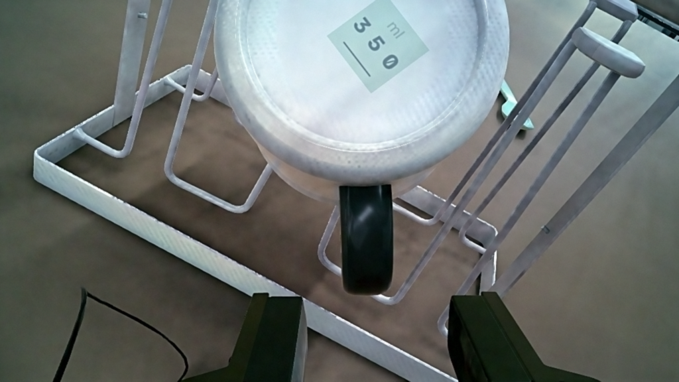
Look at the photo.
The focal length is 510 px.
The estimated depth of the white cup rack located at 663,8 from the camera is 7.1 inches.
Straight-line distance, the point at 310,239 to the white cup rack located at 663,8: 7.3 inches.
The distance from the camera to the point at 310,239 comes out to 10.8 inches.
